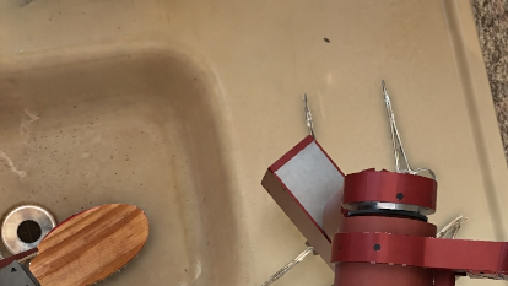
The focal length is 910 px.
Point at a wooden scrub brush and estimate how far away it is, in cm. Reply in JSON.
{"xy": [100, 247], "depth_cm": 94.8}
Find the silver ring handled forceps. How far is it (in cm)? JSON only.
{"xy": [415, 171], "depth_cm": 93.2}
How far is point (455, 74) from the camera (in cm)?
95.2
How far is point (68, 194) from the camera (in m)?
0.98
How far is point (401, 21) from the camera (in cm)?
95.0
